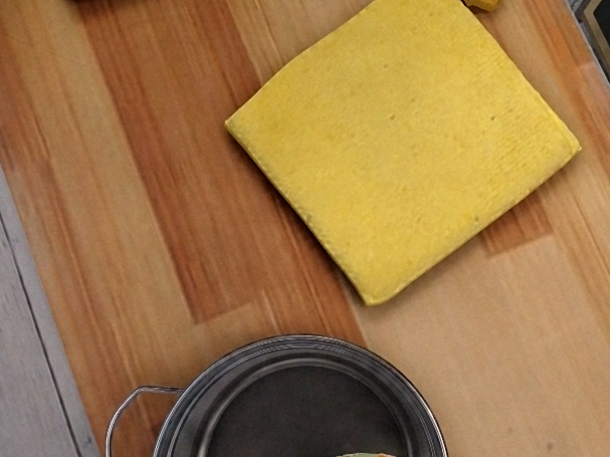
How far does the camera sit from the yellow cloth in mm?
196
would the yellow cloth be more than 80mm across
Yes.
